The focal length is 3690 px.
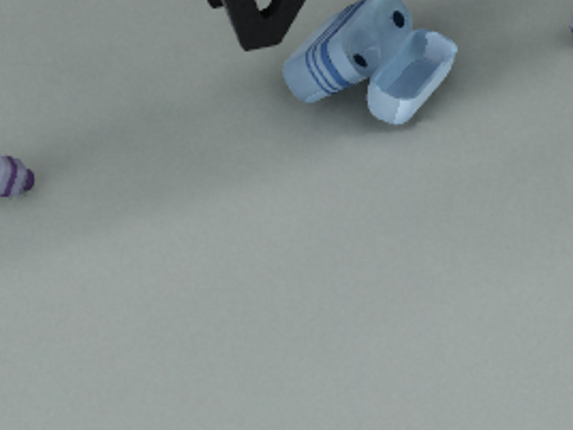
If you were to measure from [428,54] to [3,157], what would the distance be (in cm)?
17.7

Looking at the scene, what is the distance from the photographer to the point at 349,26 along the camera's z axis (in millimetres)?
1370

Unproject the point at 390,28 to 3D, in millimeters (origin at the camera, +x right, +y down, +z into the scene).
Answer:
(39, -70, 1392)

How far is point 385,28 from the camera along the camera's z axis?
4.562 ft

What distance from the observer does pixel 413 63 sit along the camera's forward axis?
1401 mm

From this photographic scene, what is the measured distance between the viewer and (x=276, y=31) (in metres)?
1.287

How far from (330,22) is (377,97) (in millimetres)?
46

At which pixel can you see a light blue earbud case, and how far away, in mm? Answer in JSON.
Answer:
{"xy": [343, 63], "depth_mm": 1366}

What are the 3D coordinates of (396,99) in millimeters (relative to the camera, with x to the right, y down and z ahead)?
(41, -43, 1363)

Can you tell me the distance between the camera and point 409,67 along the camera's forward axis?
139.9 cm

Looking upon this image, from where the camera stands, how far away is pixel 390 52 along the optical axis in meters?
1.383

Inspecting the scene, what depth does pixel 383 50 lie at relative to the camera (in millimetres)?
1381

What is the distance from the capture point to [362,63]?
1369 mm

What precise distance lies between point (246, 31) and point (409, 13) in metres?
0.133
